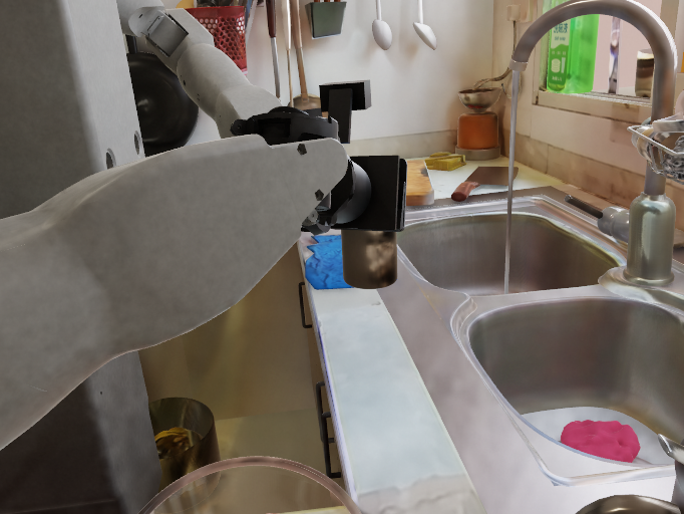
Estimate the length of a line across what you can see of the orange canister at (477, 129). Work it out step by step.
True span: about 12.2 cm
Edges: (477, 112), (477, 160)
Span in the image = 160 - 112 = 48 px
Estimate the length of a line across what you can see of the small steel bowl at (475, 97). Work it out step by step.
True span: about 9.2 cm
Edges: (460, 99), (498, 99)
Span in the image = 498 - 460 = 38 px
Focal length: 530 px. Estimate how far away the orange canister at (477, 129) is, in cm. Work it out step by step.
Distance from the camera = focal length * true span / span in the image = 530 * 12.2 / 48 = 134.7 cm
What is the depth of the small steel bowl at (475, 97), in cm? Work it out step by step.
Distance from the camera = focal length * true span / span in the image = 530 * 9.2 / 38 = 128.3 cm
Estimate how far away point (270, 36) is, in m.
1.30
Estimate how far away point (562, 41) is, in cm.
109.8
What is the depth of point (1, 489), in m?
0.59
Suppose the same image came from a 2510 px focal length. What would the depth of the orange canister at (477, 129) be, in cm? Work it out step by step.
Distance from the camera = focal length * true span / span in the image = 2510 * 12.2 / 48 = 638.0 cm
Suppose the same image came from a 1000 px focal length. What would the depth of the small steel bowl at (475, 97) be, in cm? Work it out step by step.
Distance from the camera = focal length * true span / span in the image = 1000 * 9.2 / 38 = 242.1 cm
